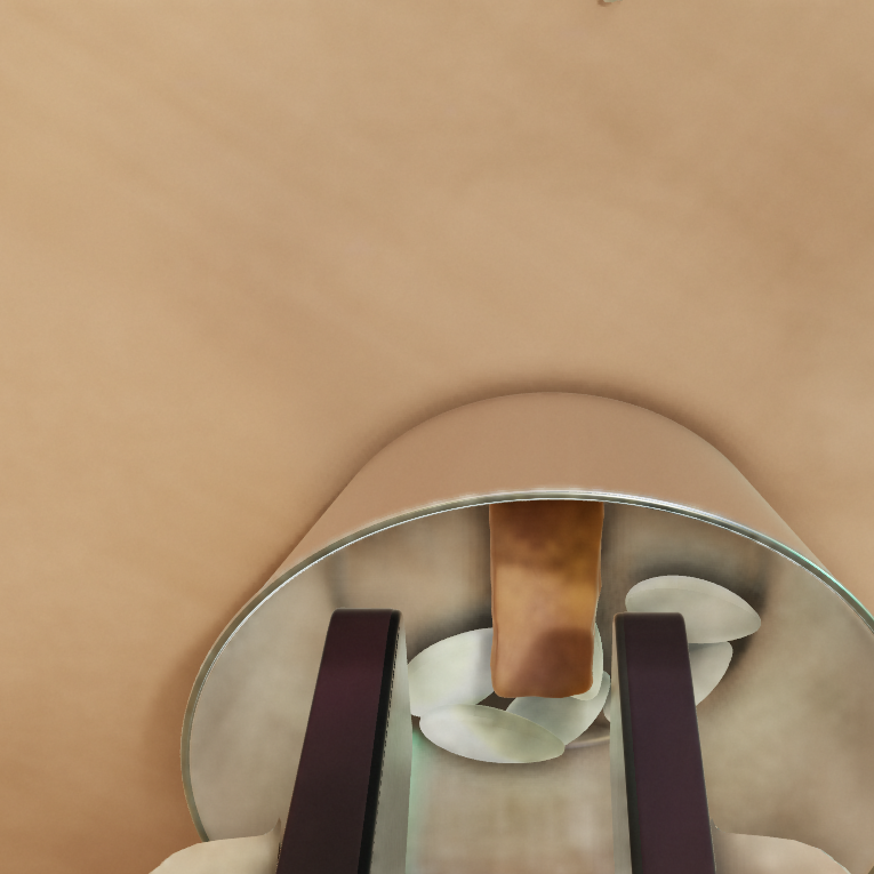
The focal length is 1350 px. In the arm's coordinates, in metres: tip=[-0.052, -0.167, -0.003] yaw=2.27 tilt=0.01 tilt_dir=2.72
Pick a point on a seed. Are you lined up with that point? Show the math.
Seed: pixel (480, 727)
Going straight down, the gripper lands at: (507, 600)
Error right in the picture ≈ -0.003 m
Error up in the picture ≈ -0.019 m
Picture right, in the arm's axes = (cos(yaw), sin(yaw)) = (cos(2.27), sin(2.27)) = (-0.644, 0.765)
Picture up, in the arm's axes = (-sin(yaw), cos(yaw)) = (-0.765, -0.644)
Move = error right × picture right + error up × picture up = -0.003 × (-0.644, 0.765) + (-0.019) × (-0.765, -0.644) = (0.016, 0.010) m
Goal = tip + move = (-0.052, -0.167) + (0.016, 0.010) = (-0.036, -0.157) m
Length of the move = √(0.016² + 0.010²) = 0.019 m
Lined up (within 0.02 m)? 0.019 < 0.02, so yes
